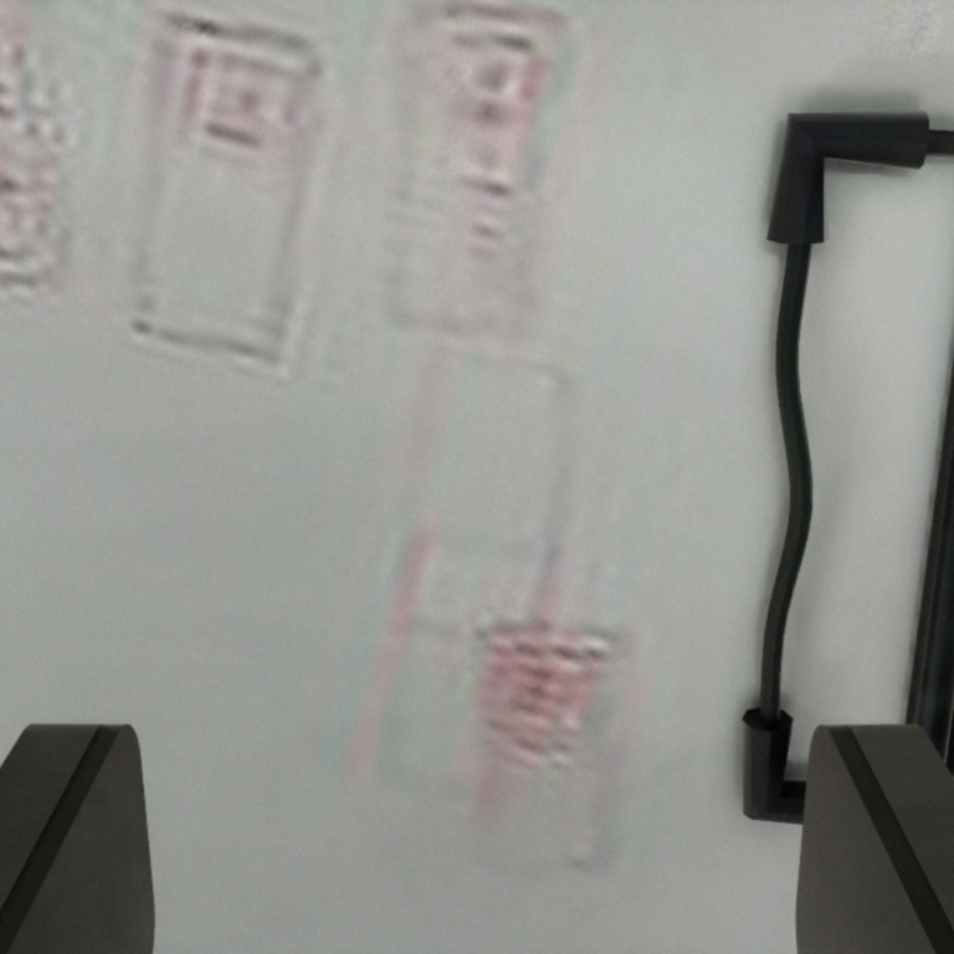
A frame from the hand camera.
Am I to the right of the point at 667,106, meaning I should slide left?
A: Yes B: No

B

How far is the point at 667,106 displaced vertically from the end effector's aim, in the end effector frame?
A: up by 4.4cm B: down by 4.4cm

A

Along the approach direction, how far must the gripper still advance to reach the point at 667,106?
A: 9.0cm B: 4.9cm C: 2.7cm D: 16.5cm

A

